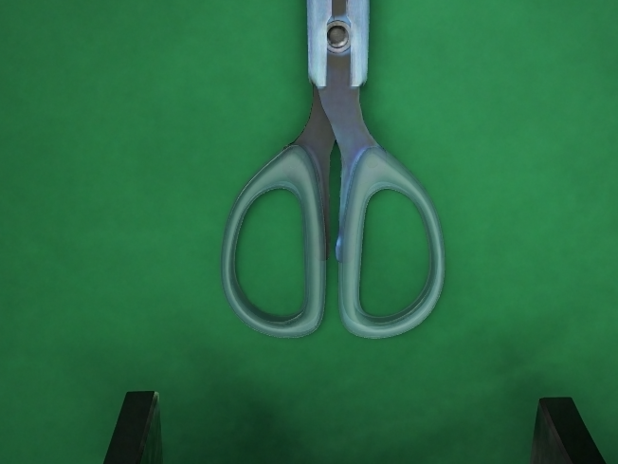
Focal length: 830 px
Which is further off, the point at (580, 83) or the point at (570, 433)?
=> the point at (580, 83)
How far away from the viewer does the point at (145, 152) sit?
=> 23.4 centimetres or so.
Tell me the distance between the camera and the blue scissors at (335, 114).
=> Somewhere near 22.8 centimetres.
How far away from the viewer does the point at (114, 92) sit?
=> The camera is 22.9 centimetres from the point at (114, 92).
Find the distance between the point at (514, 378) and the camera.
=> The camera is 25.0 centimetres from the point at (514, 378).
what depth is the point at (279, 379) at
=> It's 25.4 centimetres away.
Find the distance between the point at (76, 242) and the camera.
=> Roughly 24.0 centimetres from the viewpoint.
